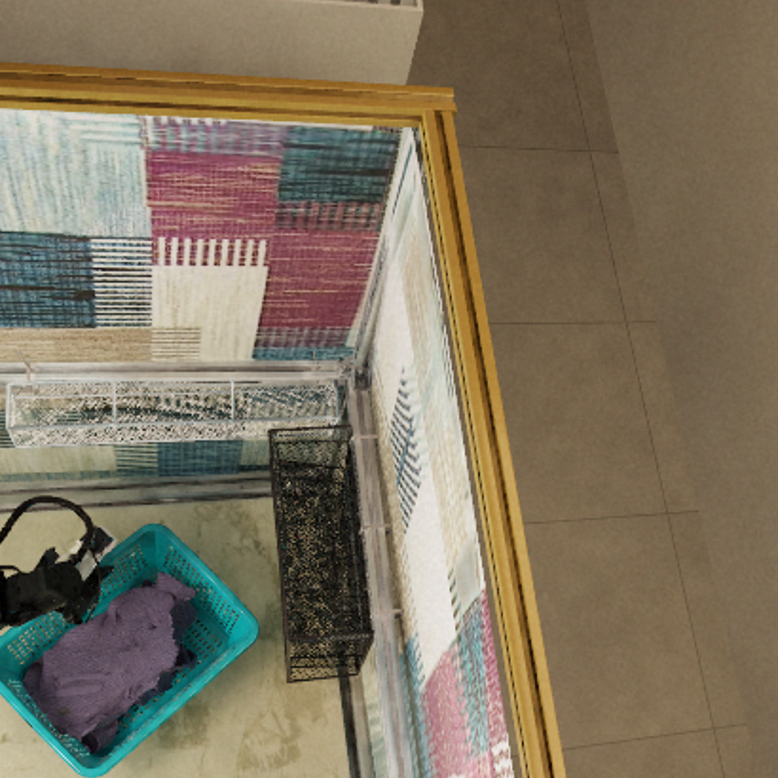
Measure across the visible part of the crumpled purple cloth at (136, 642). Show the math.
True size ≈ 29.2 cm
Edge pixels: (50, 720), (196, 590)
Size in the image = sqrt((196 - 50)^2 + (720 - 590)^2) = 195 px
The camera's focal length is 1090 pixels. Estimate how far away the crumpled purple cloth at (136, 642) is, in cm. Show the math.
Distance = focal length * true size / size in the image = 1090 * 29.2 / 195 = 163.2 cm
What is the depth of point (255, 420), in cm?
158.6
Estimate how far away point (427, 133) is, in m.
1.11
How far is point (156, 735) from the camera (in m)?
1.76
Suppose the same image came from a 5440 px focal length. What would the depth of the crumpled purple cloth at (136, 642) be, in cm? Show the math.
Distance = focal length * true size / size in the image = 5440 * 29.2 / 195 = 814.6 cm
